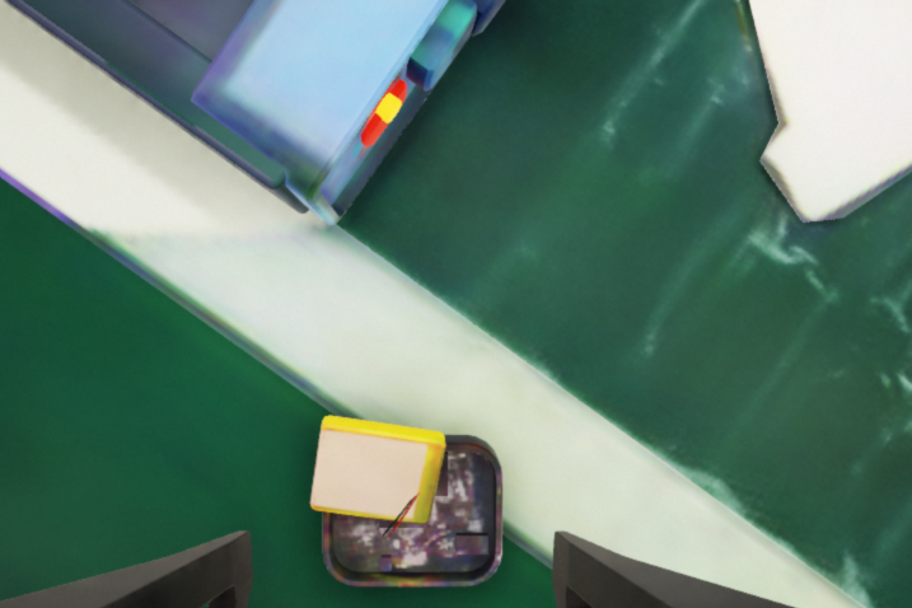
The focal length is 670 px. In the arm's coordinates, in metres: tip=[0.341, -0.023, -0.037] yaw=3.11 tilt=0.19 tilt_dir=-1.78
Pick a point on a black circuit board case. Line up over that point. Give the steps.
Black circuit board case: at (388, 509)
Where the gripper would land: (402, 521)
Error right in the image ≈ -0.004 m
Error up in the image ≈ 0.005 m
Image right, in the arm's axes = (cos(yaw), sin(yaw)) = (cos(3.11), sin(3.11)) = (-1.000, 0.032)
Image up, in the arm's axes = (-sin(yaw), cos(yaw)) = (-0.032, -1.000)
Move = error right × image right + error up × image up = -0.004 × (-1.000, 0.032) + 0.005 × (-0.032, -1.000) = (0.004, -0.005) m
Target = tip + move = (0.341, -0.023) + (0.004, -0.005) = (0.345, -0.028) m
Distance to move = √(0.004² + (-0.005)²) = 0.006 m
Lined up to begin with (within 0.02 m)? 0.006 < 0.02, so yes
